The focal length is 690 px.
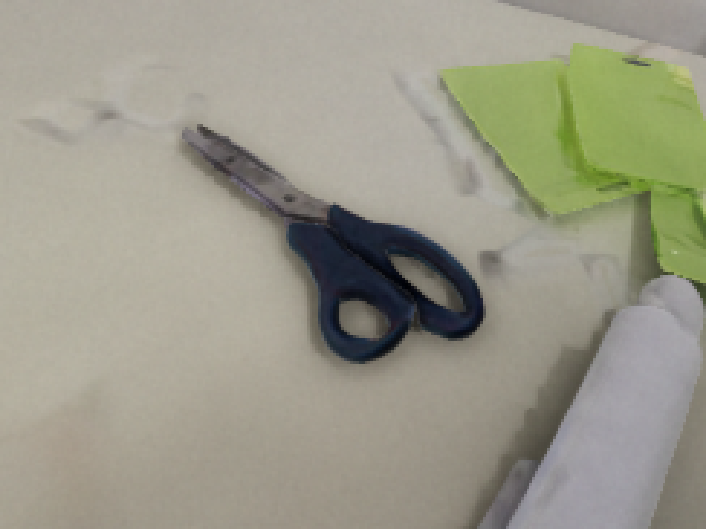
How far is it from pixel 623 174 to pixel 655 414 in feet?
0.632

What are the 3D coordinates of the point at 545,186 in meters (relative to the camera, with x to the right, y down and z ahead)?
(0.123, -0.048, 0.412)

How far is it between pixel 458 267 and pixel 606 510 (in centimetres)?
15.1

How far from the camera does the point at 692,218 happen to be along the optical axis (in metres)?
0.396

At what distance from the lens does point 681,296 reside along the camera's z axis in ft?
1.032

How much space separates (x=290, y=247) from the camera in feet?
1.206

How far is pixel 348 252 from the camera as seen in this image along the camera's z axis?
359mm

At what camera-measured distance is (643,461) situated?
0.252m

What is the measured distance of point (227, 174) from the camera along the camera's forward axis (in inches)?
15.40

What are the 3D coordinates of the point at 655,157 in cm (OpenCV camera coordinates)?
(20.4, -7.0, 41.9)

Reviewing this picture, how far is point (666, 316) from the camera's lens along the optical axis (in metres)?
0.294

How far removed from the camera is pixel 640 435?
256mm

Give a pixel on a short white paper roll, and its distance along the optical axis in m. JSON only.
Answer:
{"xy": [606, 481], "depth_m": 0.244}
